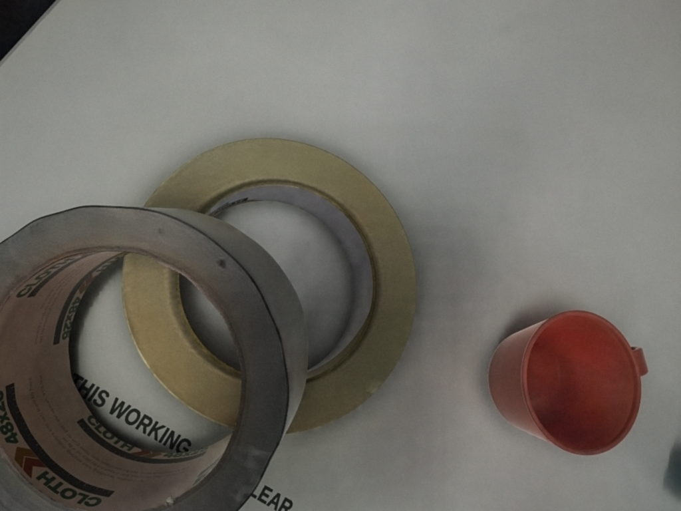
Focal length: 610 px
measured depth of the red cup at (x=550, y=376) ... 11 in.
d(the beige masking tape roll at (x=281, y=163), the red cup at (x=550, y=376)) ... 6 in.
viewer distance to the beige masking tape roll at (x=281, y=163) ... 10 in.
estimated 3D distance, the surface at (x=494, y=364) to the surface at (x=500, y=135) ... 5 in.
